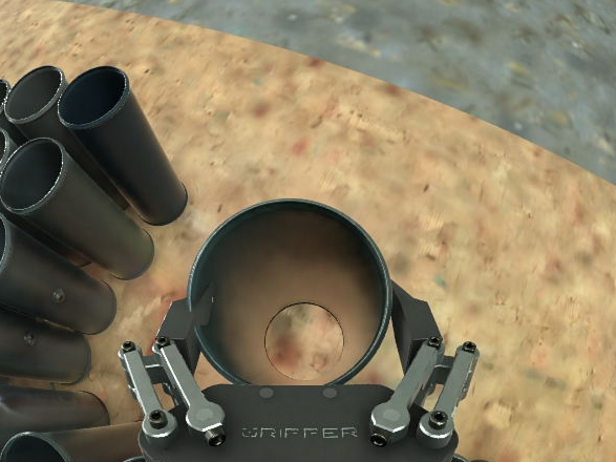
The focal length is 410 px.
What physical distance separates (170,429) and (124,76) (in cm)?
40.2

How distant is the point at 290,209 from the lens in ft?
0.632

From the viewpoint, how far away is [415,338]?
15.1 centimetres

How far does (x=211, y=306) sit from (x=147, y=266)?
438 millimetres

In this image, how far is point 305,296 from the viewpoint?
0.400 m

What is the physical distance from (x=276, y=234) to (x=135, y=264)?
409 mm

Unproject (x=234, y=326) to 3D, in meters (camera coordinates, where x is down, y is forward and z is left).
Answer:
(0.062, 0.261, 0.048)

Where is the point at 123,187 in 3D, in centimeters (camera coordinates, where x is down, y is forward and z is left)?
(-5.6, 50.1, 24.1)

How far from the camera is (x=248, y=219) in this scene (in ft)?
0.628

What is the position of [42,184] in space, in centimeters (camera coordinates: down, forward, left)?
(-5.4, 42.0, 31.7)

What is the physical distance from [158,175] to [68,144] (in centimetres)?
12.9

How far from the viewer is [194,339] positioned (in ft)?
0.534

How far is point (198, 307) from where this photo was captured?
0.564ft

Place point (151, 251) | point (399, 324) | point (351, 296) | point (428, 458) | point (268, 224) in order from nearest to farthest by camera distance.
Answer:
point (428, 458) < point (399, 324) < point (268, 224) < point (351, 296) < point (151, 251)

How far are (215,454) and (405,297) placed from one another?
110 mm

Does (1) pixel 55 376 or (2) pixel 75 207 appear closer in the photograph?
(2) pixel 75 207

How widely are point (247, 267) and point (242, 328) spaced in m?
0.069

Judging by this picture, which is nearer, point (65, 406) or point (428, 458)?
point (428, 458)

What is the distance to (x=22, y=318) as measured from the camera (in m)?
0.402

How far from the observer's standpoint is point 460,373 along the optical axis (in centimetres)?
12.1

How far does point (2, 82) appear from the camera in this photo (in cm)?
41.4

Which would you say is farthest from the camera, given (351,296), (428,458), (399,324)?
(351,296)

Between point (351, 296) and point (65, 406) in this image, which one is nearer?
point (351, 296)
